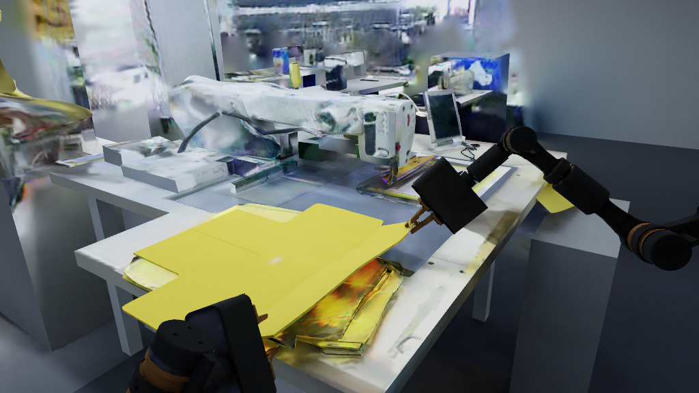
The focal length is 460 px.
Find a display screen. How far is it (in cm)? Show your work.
Pixel: (440, 111)
Edges: (439, 90), (449, 144)
Size in the image = √((449 - 439)² + (144 - 90)²) = 55 px
Real size ≈ 22.9 cm
Distance = focal length · real size / size in the image = 460 · 22.9 / 55 = 191.5 cm
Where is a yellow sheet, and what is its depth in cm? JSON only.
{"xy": [285, 284], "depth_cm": 89.3}
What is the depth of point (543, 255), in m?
1.454
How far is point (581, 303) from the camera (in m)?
1.433
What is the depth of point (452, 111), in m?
1.926
